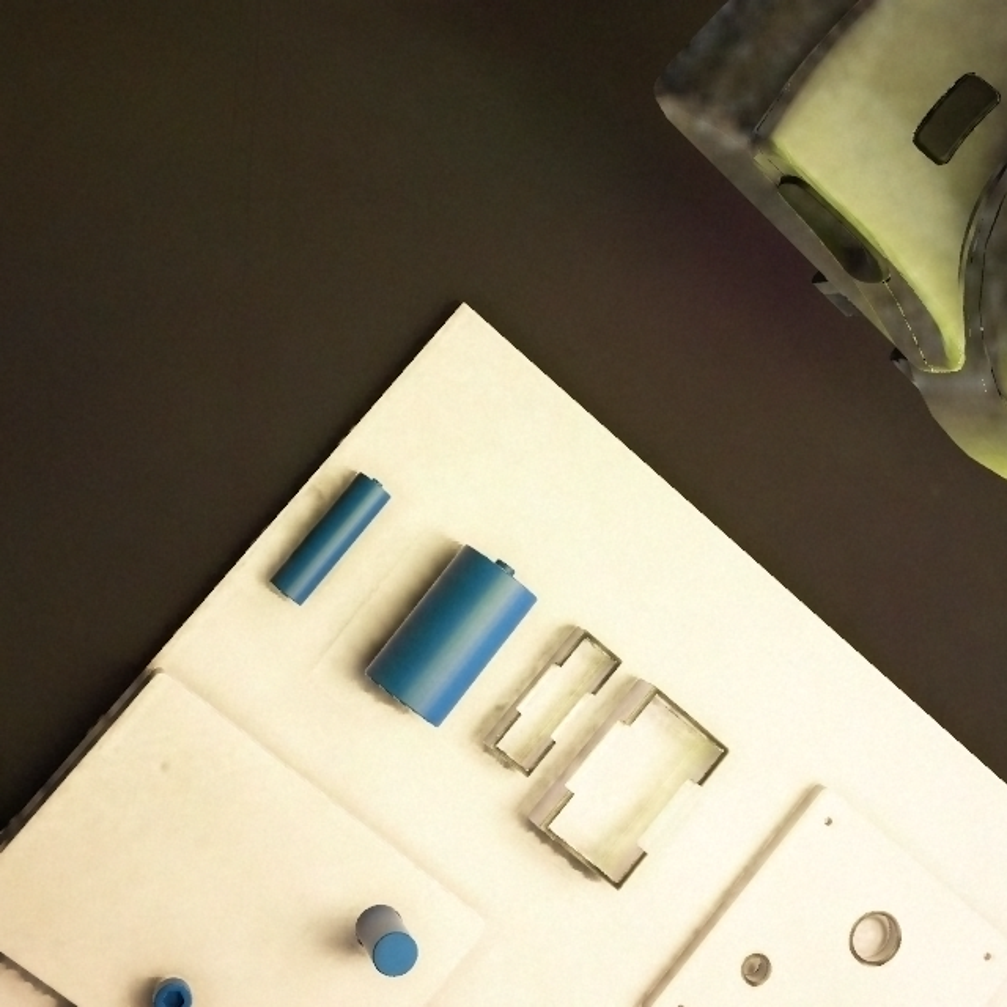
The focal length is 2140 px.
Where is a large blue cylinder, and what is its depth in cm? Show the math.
Position in the image: (449, 608)
Opposite edges: (399, 701), (507, 564)
Span in pixels = √((507 - 399)² + (701 - 564)²) = 174 px
Real span ≈ 6.2 cm
Depth = focal length × real span / span in pixels = 2140 × 6.2 / 174 = 76.3 cm
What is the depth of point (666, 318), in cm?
80.8
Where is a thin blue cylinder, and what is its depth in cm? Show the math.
Position in the image: (307, 560)
Opposite edges: (283, 594), (377, 481)
Span in pixels = √((377 - 283)² + (594 - 481)²) = 147 px
Real span ≈ 5.1 cm
Depth = focal length × real span / span in pixels = 2140 × 5.1 / 147 = 74.2 cm
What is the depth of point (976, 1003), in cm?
85.3
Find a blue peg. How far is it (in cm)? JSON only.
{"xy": [384, 946], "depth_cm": 73.1}
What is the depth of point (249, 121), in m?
0.752
